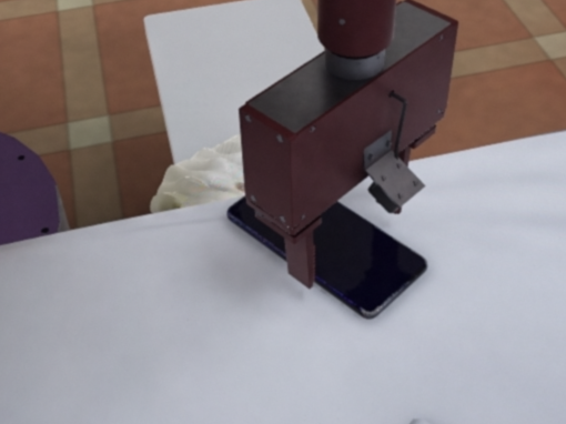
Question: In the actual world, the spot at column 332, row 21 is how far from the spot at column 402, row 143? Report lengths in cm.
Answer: 13.1 cm

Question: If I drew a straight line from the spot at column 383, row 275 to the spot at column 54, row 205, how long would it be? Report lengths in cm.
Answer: 79.0 cm

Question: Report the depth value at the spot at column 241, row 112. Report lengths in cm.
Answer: 51.0 cm

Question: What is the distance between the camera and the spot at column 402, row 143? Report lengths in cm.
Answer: 59.6 cm

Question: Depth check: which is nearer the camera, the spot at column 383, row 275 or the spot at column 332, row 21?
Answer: the spot at column 332, row 21

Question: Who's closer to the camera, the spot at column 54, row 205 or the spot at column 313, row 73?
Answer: the spot at column 313, row 73

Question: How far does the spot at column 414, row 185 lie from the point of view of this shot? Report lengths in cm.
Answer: 57.4 cm

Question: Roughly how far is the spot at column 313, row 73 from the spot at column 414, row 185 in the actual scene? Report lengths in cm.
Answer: 10.7 cm

